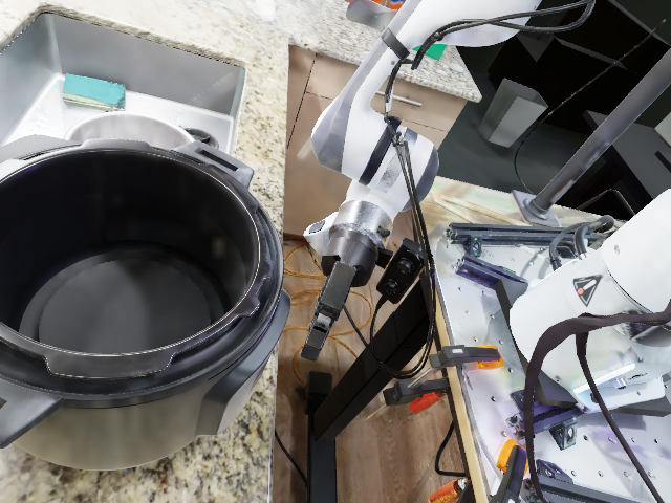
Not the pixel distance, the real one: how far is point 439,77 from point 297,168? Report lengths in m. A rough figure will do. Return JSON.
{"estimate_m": 0.52}
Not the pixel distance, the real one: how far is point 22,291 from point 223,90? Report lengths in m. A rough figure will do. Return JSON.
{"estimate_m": 0.72}
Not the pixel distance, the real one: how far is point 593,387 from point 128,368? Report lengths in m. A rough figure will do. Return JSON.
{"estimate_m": 0.38}
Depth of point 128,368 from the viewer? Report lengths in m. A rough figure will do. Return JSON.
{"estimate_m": 0.25}
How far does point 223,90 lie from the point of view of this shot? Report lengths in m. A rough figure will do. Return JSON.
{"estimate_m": 0.97}
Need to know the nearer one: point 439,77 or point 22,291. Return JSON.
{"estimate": "point 22,291"}
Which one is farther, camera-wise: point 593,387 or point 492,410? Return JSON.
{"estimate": "point 492,410"}
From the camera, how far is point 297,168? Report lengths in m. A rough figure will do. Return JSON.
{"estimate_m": 1.42}
